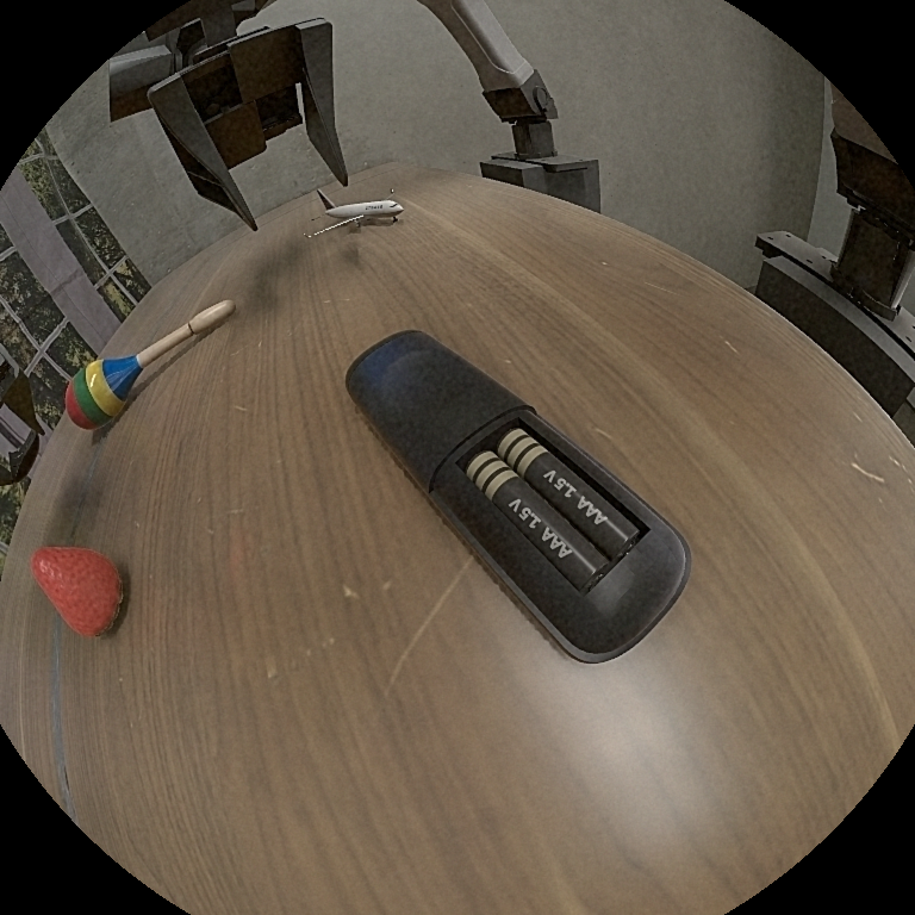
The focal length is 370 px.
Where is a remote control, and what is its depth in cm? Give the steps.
Location: (416, 409)
Opposite edges: (461, 537), (563, 435)
Size in pixels = sqrt((563 - 461)**2 + (537 - 435)**2) = 144 px
Actual size ~ 3.9 cm
Depth = focal length * actual size / size in pixels = 370 * 3.9 / 144 = 10.0 cm
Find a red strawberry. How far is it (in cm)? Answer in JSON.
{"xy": [81, 601], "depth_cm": 8.6}
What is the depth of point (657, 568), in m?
0.070
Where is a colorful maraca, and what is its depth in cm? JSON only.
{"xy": [109, 387], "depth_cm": 20.2}
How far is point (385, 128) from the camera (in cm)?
65.1
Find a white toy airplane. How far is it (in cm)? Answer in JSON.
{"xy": [361, 215], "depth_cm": 31.2}
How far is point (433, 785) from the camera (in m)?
0.064
